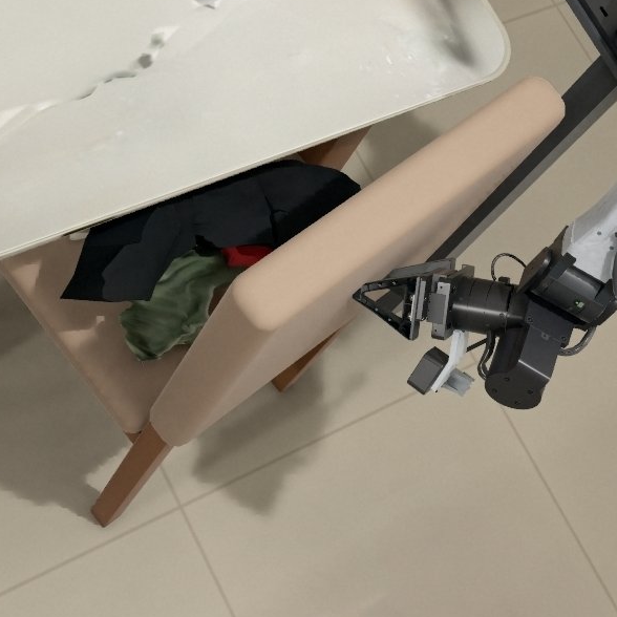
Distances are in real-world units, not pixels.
The distance separating the point at (103, 362) and the point at (141, 413) is roughly 0.08 m.
The distance separating the point at (446, 128) and the point at (298, 394) is roughly 0.63 m.
The distance separating the point at (13, 14) and the point at (279, 408) is roughly 0.96 m.
The point at (103, 362) appears at a camera distance of 1.52 m.
In this image, the depth of the point at (13, 14) is roughly 1.31 m.
